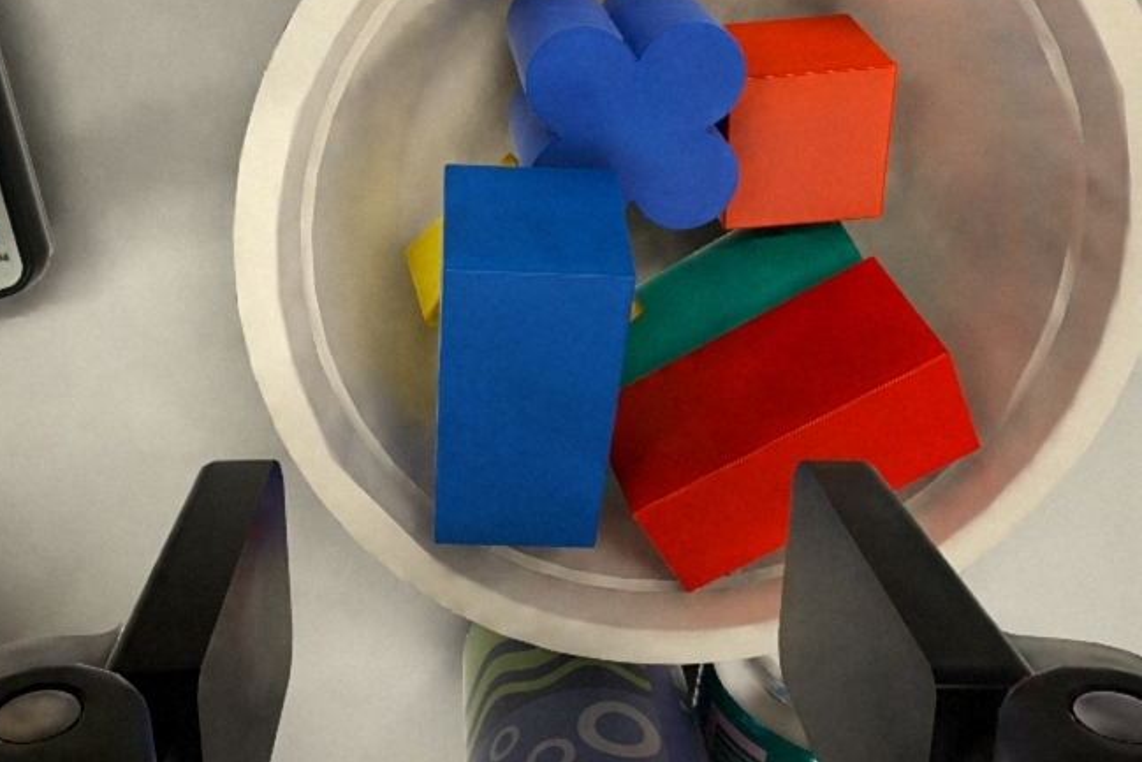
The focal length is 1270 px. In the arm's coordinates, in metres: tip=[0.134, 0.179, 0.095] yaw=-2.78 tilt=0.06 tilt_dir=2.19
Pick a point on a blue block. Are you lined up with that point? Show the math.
Blue block: at (544, 326)
Going straight down, the gripper lands at: (500, 290)
Error right in the picture ≈ 0.007 m
Error up in the picture ≈ -0.007 m
Picture right, in the arm's axes = (cos(yaw), sin(yaw)) = (cos(-2.78), sin(-2.78)) = (-0.935, -0.354)
Picture up, in the arm's axes = (-sin(yaw), cos(yaw)) = (0.354, -0.935)
Move = error right × picture right + error up × picture up = 0.007 × (-0.935, -0.354) + (-0.007) × (0.354, -0.935) = (-0.009, 0.004) m
Goal = tip + move = (0.134, 0.179) + (-0.009, 0.004) = (0.125, 0.183) m
Length of the move = √((-0.009)² + 0.004²) = 0.010 m
Lined up (within 0.02 m)? 0.010 < 0.02, so yes
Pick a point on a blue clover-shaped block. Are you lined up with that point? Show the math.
Blue clover-shaped block: at (585, 78)
Going straight down, the gripper lands at: (500, 290)
Error right in the picture ≈ 0.014 m
Error up in the picture ≈ 0.027 m
Picture right, in the arm's axes = (cos(yaw), sin(yaw)) = (cos(-2.78), sin(-2.78)) = (-0.935, -0.354)
Picture up, in the arm's axes = (-sin(yaw), cos(yaw)) = (0.354, -0.935)
Move = error right × picture right + error up × picture up = 0.014 × (-0.935, -0.354) + 0.027 × (0.354, -0.935) = (-0.004, -0.030) m
Goal = tip + move = (0.134, 0.179) + (-0.004, -0.030) = (0.130, 0.149) m
Length of the move = √((-0.004)² + (-0.030)²) = 0.030 m
Lined up (within 0.02 m)? 0.030 ≥ 0.02, so no
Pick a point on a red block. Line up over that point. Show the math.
Red block: at (731, 407)
Going straight down, the gripper lands at: (500, 290)
Error right in the picture ≈ 0.042 m
Error up in the picture ≈ -0.031 m
Picture right, in the arm's axes = (cos(yaw), sin(yaw)) = (cos(-2.78), sin(-2.78)) = (-0.935, -0.354)
Picture up, in the arm's axes = (-sin(yaw), cos(yaw)) = (0.354, -0.935)
Move = error right × picture right + error up × picture up = 0.042 × (-0.935, -0.354) + (-0.031) × (0.354, -0.935) = (-0.050, 0.014) m
Goal = tip + move = (0.134, 0.179) + (-0.050, 0.014) = (0.084, 0.193) m
Length of the move = √((-0.050)² + 0.014²) = 0.052 m
Already lined up (within 0.02 m)? 0.052 ≥ 0.02, so no
